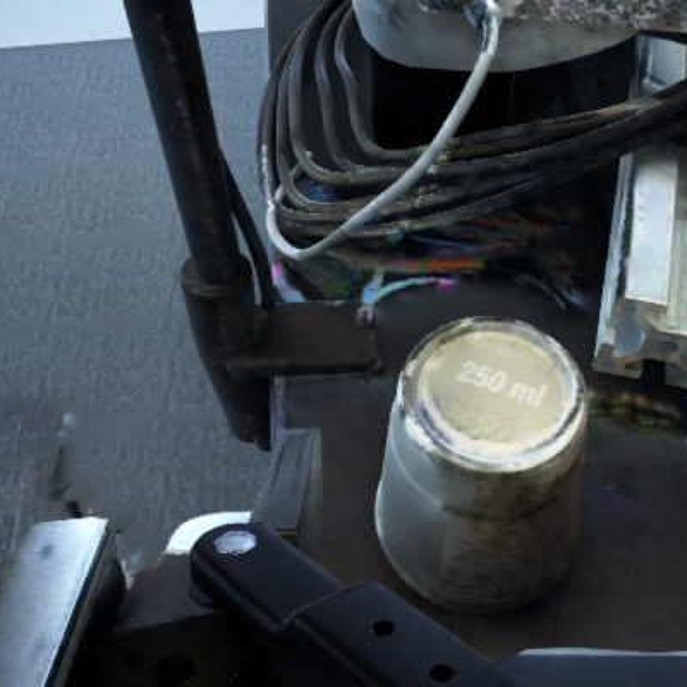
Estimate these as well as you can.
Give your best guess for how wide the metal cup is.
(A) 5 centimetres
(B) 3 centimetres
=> (A)
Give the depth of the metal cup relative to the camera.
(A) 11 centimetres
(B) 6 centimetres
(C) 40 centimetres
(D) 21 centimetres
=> (D)
